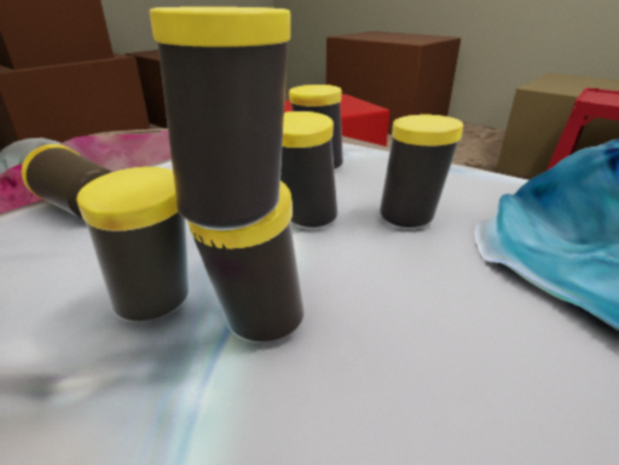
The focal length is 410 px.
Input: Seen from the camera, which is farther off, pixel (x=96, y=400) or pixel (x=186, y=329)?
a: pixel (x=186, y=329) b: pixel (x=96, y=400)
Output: a: pixel (x=186, y=329)
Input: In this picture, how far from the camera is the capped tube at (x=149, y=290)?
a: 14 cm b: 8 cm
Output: a: 14 cm
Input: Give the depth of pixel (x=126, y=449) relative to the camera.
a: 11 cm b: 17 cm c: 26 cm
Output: a: 11 cm
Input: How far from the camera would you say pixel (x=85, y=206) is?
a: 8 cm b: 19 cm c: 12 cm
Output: c: 12 cm
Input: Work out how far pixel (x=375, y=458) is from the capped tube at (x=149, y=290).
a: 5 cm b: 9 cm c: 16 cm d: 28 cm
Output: b: 9 cm
